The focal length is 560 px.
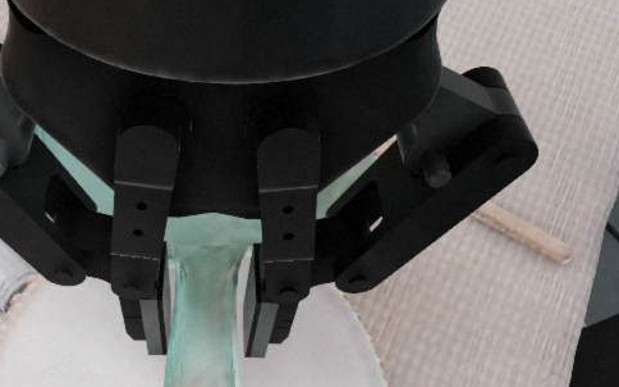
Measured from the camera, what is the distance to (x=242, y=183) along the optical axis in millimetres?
124

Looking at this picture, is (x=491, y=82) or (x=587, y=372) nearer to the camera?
(x=491, y=82)

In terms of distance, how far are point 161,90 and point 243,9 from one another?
4.2cm

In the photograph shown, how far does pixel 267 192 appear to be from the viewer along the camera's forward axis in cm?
11.8

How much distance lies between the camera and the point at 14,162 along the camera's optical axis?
0.120 m

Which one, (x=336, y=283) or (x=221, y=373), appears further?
(x=221, y=373)

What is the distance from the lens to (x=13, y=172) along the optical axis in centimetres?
12.1

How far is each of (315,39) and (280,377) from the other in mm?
225

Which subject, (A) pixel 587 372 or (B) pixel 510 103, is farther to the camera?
(A) pixel 587 372

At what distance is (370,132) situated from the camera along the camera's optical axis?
0.389 ft

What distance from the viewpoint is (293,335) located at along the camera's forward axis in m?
0.281

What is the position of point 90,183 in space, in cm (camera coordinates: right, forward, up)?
(-9.1, 22.4, 0.5)

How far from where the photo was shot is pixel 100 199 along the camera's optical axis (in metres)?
0.221

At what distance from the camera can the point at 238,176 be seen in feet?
0.402

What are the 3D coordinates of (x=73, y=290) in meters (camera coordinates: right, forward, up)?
(-0.122, 0.269, -0.049)

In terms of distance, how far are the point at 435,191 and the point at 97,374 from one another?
196 mm

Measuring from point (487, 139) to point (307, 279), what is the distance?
5.5cm

